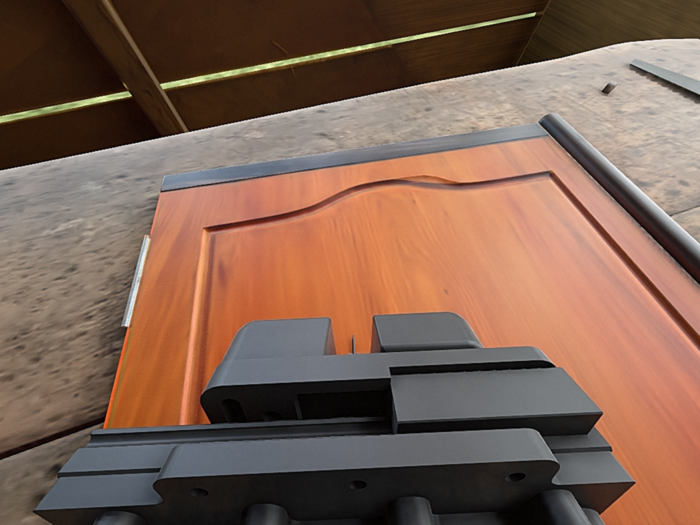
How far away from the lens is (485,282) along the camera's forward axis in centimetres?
18.9

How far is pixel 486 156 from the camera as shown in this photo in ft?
0.856

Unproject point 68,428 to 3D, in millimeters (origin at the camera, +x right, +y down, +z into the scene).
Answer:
(-182, 108, 161)

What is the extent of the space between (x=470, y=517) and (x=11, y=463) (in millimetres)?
269

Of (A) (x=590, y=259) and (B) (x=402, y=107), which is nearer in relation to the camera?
(A) (x=590, y=259)

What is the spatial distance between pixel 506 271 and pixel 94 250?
359 mm

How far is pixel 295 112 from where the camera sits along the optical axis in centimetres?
34.2

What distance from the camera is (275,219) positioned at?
22.6cm

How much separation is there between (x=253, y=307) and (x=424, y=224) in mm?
155

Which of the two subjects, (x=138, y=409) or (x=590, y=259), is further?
(x=590, y=259)

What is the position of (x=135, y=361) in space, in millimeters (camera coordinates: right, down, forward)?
(-142, 65, 164)

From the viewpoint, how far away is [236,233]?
21.5 centimetres

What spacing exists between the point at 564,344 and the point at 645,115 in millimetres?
385

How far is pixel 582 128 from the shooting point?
1.022 ft

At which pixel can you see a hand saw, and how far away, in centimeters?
[672,77], 36.5 centimeters

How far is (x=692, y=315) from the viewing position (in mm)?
174

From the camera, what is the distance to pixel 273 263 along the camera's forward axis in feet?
0.655

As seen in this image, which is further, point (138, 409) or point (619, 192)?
point (619, 192)
